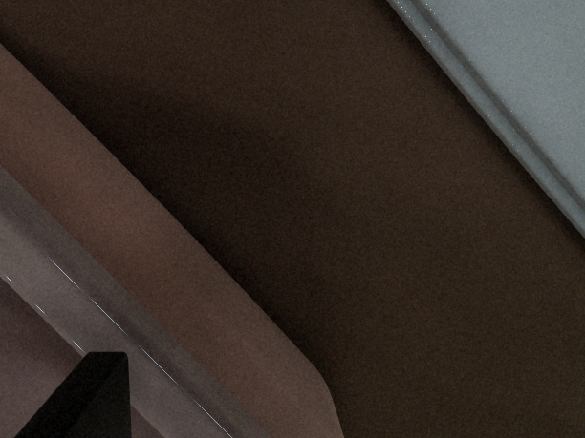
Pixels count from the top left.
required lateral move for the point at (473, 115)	right
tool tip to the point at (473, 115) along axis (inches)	5.9
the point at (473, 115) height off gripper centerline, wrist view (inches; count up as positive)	1.7
